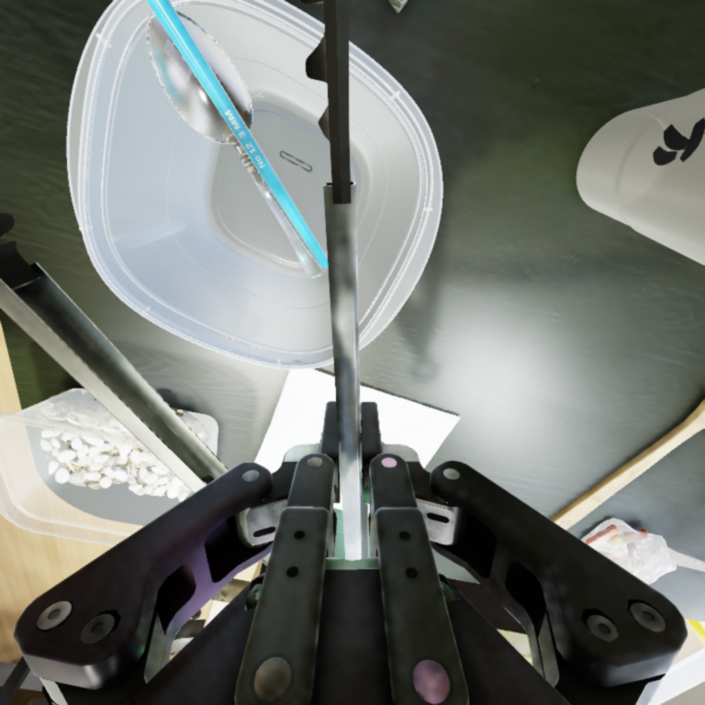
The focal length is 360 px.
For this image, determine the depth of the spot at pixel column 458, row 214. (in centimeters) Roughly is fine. I'd say 25 centimeters.
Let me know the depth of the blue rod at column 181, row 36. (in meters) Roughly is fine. Estimated at 0.14 meters.
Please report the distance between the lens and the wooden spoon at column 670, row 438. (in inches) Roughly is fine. Maybe 14 inches.
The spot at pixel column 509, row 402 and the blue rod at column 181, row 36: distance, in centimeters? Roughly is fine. About 33 centimeters, straight-line.
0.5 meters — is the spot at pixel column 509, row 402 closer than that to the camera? yes
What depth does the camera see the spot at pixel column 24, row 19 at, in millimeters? I'd say 204 millimeters.
